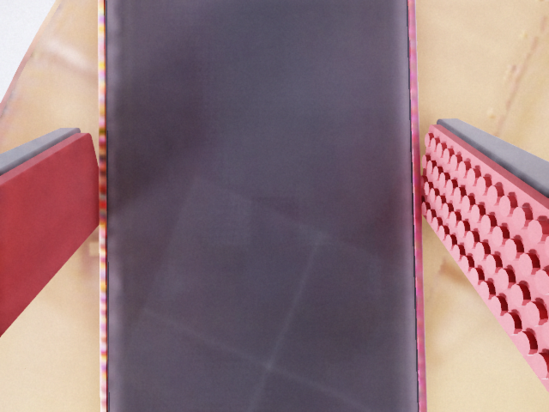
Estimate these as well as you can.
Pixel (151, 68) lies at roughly 0.097 meters from the camera.
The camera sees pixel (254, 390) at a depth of 0.094 meters.
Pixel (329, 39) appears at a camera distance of 0.096 meters.
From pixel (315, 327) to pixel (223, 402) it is 0.028 meters.
